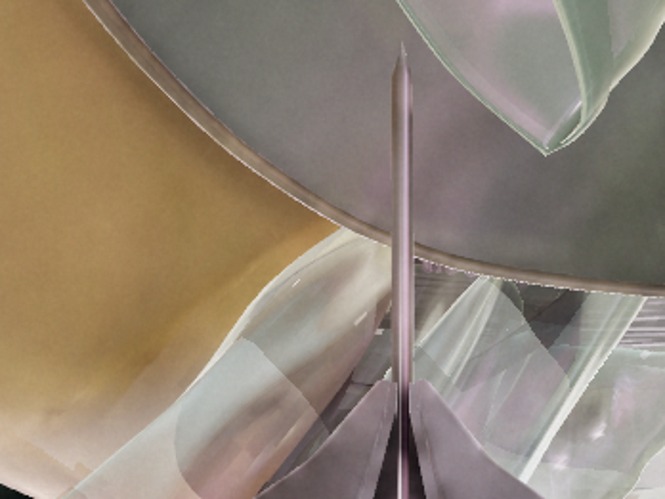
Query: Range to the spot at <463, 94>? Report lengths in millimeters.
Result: 189 millimeters
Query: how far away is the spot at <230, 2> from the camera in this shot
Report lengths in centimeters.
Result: 15.3 centimeters
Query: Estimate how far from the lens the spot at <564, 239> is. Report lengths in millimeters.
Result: 190 millimeters
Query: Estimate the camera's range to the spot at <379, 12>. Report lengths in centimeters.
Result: 17.5 centimeters
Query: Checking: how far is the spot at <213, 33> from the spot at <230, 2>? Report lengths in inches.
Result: 0.3 inches
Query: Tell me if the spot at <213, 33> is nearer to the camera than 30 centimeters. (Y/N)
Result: Y
